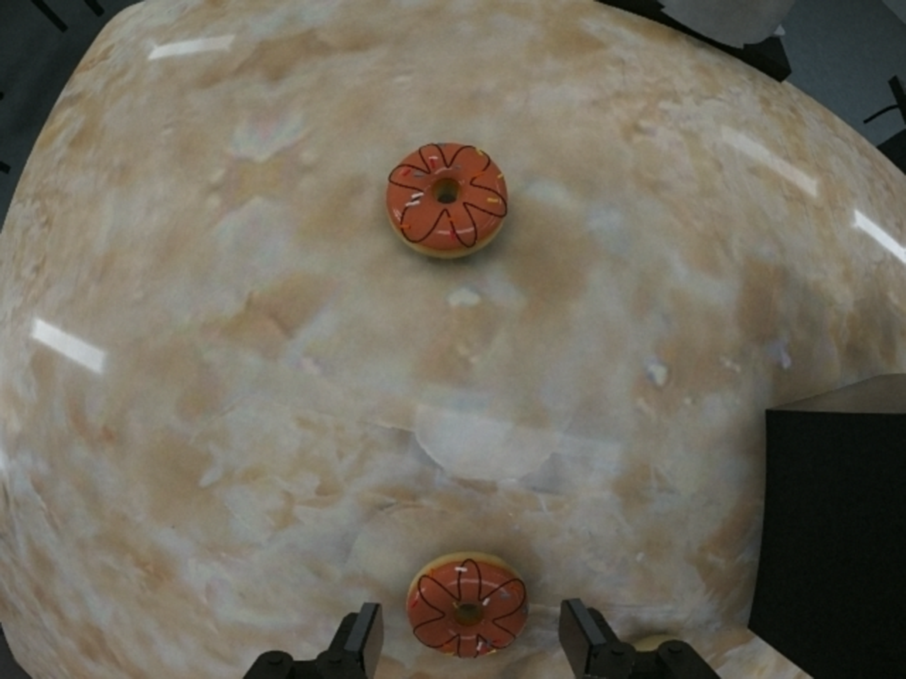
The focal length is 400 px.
Is the gripper lined up with the orange mini donut at (446, 633) to within 3.6 centimeters? (yes/no) -> Yes.
How far off is the surface at (290, 423) from the hand's fingertips, in centimeters? Round it. -> About 12 centimeters.
What three-part shift, in the hand's frame, reaches the surface at (833, 285), in centimeters? Round it. -> 25 centimeters to the right, 16 centimeters up, 3 centimeters forward.
Please estimate how far the surface at (695, 159) lies ahead of the gripper tips along its pointing axis. Give it in centimeters. Round it. -> About 3 centimeters.
Gripper-to-surface at (695, 159) alignment offset, please. Give it in centimeters. Round it. -> 14 centimeters to the right, 23 centimeters up.
